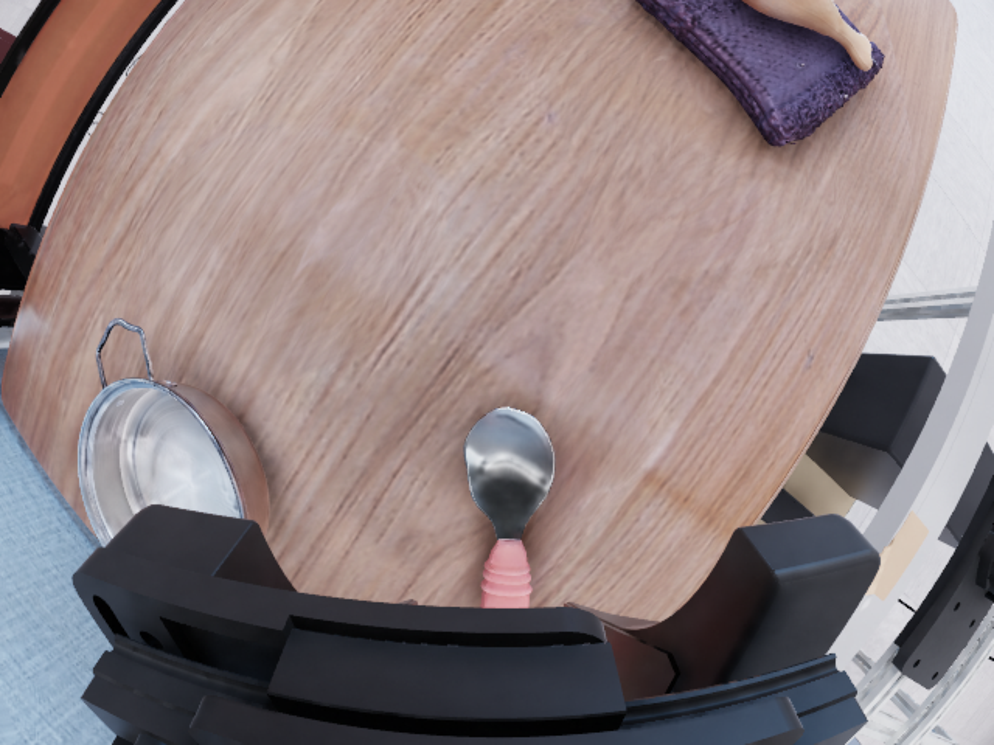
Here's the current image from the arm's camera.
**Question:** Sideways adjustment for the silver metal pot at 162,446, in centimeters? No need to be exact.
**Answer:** 15 centimeters left.

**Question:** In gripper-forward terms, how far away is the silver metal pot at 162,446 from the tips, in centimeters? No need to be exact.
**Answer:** 4 centimeters.

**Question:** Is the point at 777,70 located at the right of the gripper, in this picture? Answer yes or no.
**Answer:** Yes.

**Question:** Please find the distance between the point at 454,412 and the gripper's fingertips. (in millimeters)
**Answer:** 73 millimeters.

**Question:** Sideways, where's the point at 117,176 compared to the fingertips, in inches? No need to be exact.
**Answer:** 8 inches left.

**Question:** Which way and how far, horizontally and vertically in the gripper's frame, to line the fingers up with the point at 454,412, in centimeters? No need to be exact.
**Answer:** 1 centimeter left; 6 centimeters up.

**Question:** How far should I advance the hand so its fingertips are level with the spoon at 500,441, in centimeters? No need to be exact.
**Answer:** 3 centimeters.

